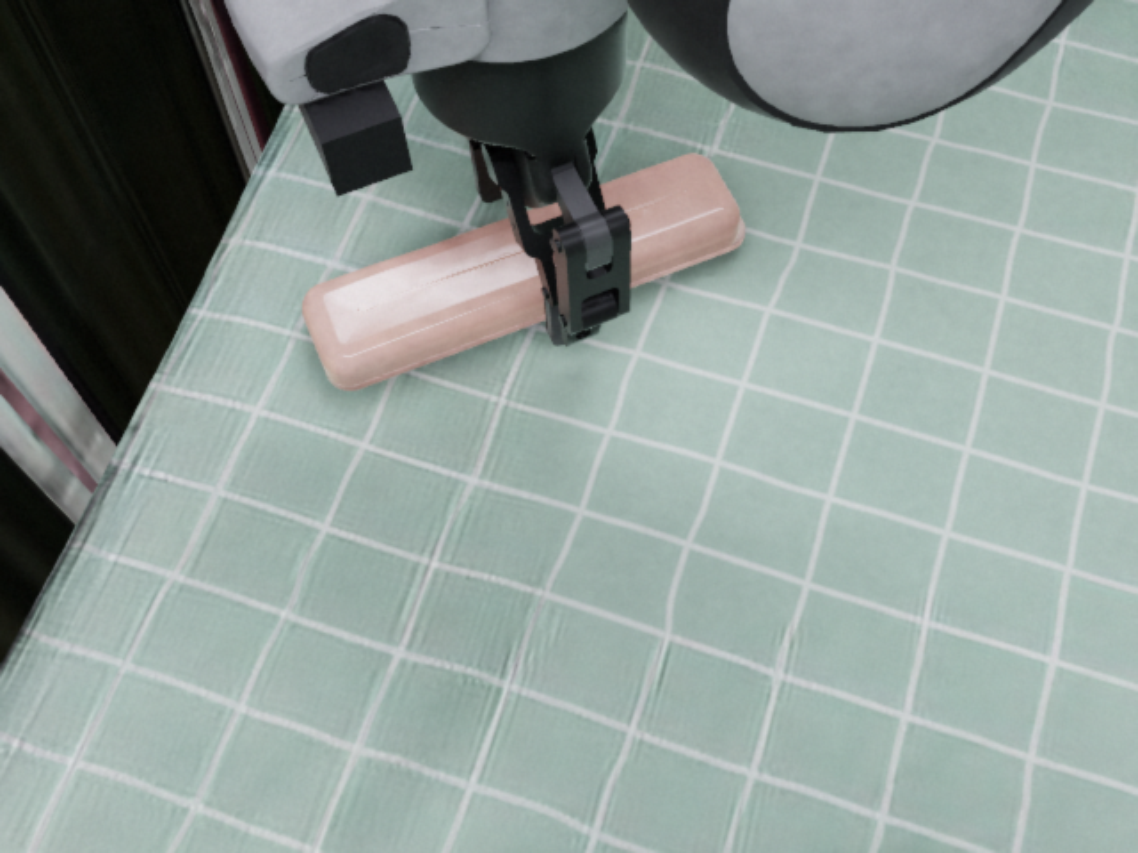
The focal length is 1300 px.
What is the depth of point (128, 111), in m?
0.948
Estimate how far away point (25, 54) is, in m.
0.562
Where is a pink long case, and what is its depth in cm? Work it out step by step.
Location: (372, 301)
Opposite edges: (406, 254), (442, 353)
Size in pixels = √((442 − 406)² + (353 − 254)²) = 105 px
Physical size ≈ 4.5 cm
Depth = focal length × physical size / size in pixels = 1300 × 4.5 / 105 = 55.7 cm
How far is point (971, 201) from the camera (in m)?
0.590
